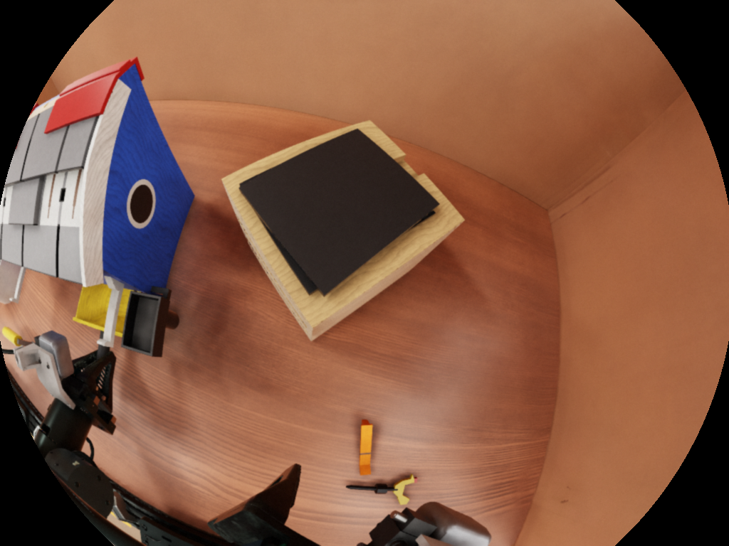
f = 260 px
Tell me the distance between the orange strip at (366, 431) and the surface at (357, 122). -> 20.5 in.
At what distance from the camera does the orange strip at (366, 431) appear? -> 10.5 in.
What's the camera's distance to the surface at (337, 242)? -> 7.1 in.
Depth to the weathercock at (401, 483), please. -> 10.0 in.
